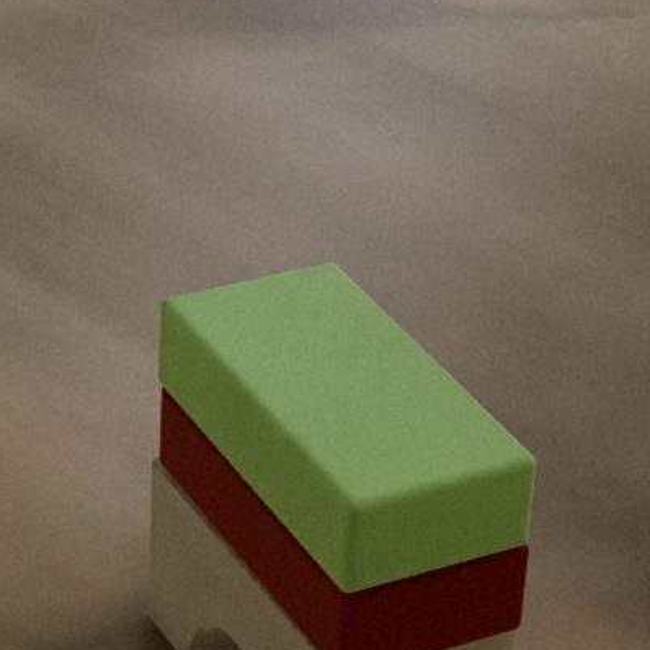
distance from camera to the green rectangular block located at (418, 472)? Roughly is fine.
Answer: approx. 39 centimeters
depth check: pixel (319, 543) vs pixel (294, 147), which is farther
Answer: pixel (294, 147)
Is pixel (611, 10) located more distant from the camera compared to pixel (284, 226)? Write 1 for yes and 0 for no.
Answer: 1
